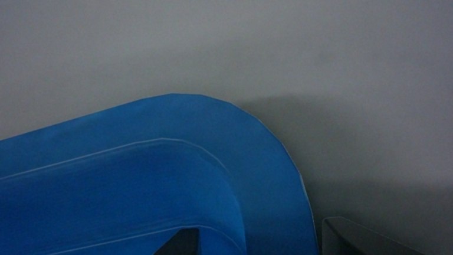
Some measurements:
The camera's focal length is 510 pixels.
Relative to the camera, the point at (94, 169) sits at a depth of 5.0 inches.
Relative to the camera, the point at (45, 5) sits at a depth of 8.5 inches.
Relative to the camera, the point at (269, 124) sits at a depth of 5.9 inches.
